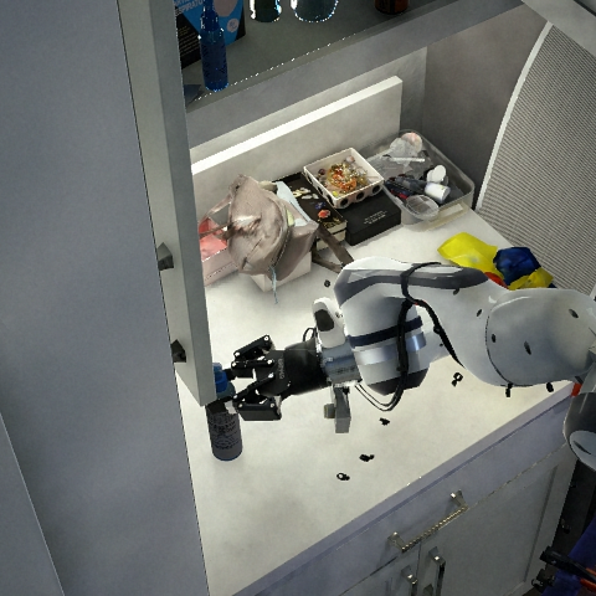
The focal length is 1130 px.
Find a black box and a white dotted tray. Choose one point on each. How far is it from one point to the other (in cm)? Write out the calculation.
Black box: at (374, 217), depth: about 203.7 cm
White dotted tray: at (370, 188), depth: about 205.1 cm
Offset in the image plane: about 5.5 cm
Depth offset = 205.1 - 203.7 = 1.4 cm
Total distance = sqrt(offset in the image plane^2 + depth offset^2) = sqrt(5.5^2 + 1.4^2) = 5.7 cm
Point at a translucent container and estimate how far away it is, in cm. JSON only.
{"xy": [446, 215], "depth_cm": 207.0}
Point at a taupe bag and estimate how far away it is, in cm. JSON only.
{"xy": [277, 251], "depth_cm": 185.2}
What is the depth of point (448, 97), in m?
2.078
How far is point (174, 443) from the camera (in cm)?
109.8
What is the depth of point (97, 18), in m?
0.735
